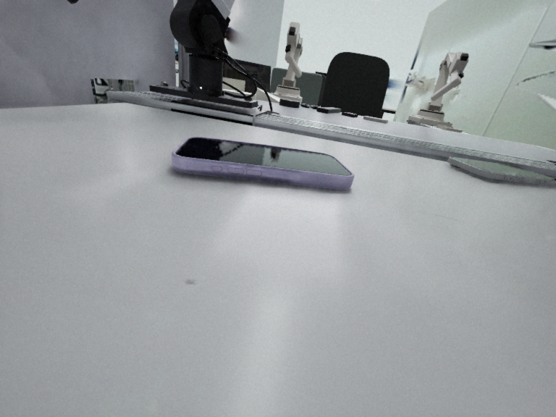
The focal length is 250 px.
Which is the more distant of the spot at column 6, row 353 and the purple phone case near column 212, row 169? the purple phone case near column 212, row 169
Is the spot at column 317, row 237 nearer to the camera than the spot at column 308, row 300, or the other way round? the spot at column 308, row 300
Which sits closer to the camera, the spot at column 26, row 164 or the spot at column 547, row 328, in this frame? the spot at column 547, row 328
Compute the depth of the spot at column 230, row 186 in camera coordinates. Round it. 18 cm
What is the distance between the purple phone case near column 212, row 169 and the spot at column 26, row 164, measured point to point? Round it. 12 cm
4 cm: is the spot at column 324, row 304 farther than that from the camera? yes
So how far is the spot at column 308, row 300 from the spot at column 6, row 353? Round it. 9 cm
